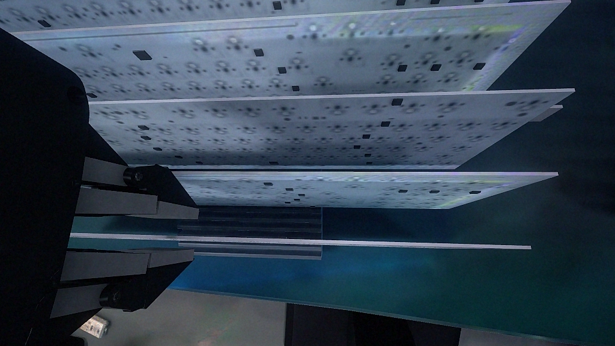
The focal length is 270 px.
Query: From where the fingers are now, what move reaches the spot at pixel x=286, y=227? Give all three directions.
Result: right by 45 millimetres; up by 6 millimetres; forward by 112 millimetres
Query: How far laterally do the gripper fingers have to travel to be aligned with the spot at pixel x=399, y=131?
Result: right by 133 millimetres
Query: Fingertips: closer than 600 millimetres to the spot at pixel x=576, y=339?
Result: yes
